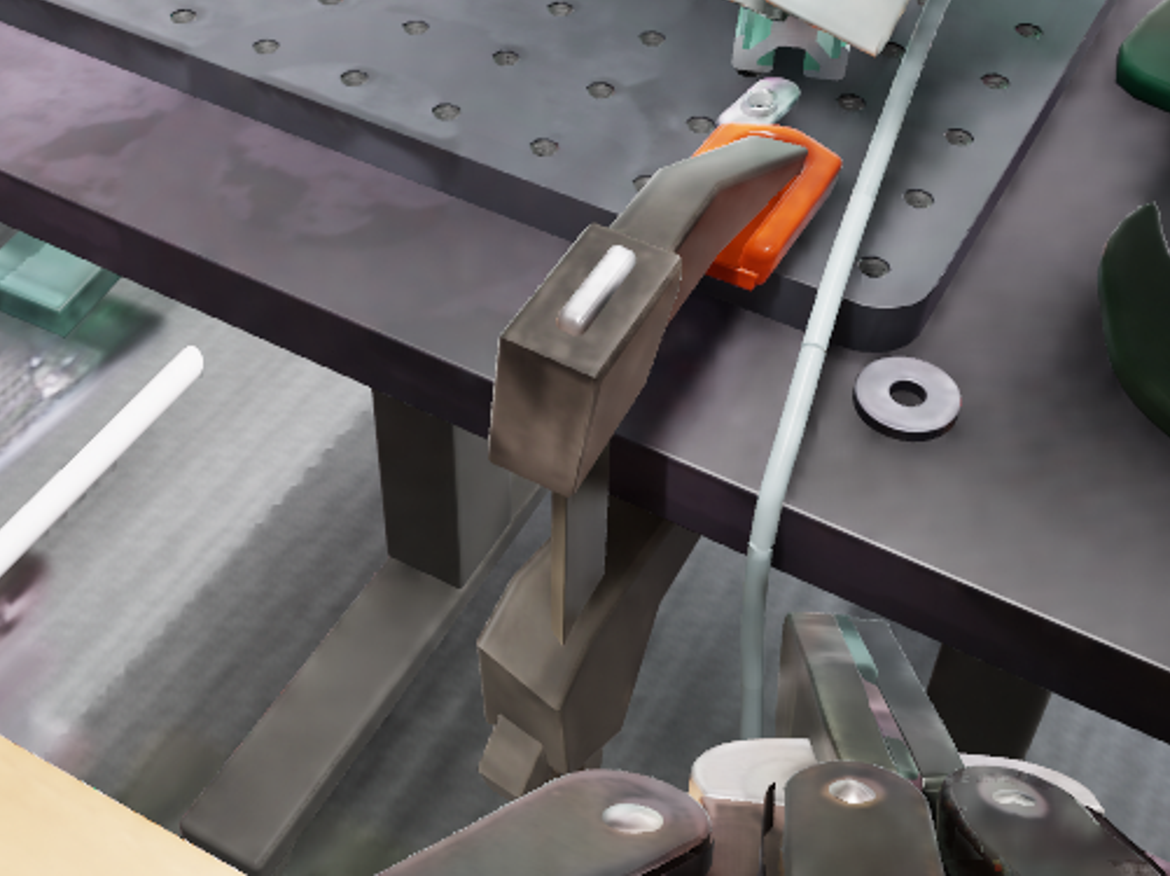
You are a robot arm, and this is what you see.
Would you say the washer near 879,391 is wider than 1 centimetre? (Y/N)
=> Y
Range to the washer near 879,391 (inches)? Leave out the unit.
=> 11.3
